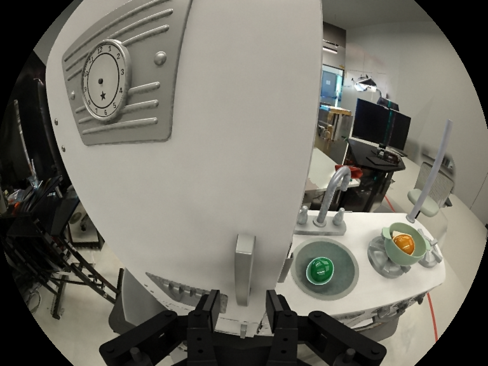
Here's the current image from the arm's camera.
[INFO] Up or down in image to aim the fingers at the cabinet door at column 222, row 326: down
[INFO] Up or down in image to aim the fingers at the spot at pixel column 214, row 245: up
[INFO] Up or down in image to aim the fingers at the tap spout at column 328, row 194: up
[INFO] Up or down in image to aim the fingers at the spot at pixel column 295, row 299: down
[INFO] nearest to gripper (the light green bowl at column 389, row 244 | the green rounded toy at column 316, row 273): the green rounded toy
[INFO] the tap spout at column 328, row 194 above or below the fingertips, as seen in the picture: above
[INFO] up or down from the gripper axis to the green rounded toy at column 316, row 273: down
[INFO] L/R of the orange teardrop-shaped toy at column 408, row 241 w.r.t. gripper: right
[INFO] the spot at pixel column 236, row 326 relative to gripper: left 2cm, down 23cm and forward 24cm
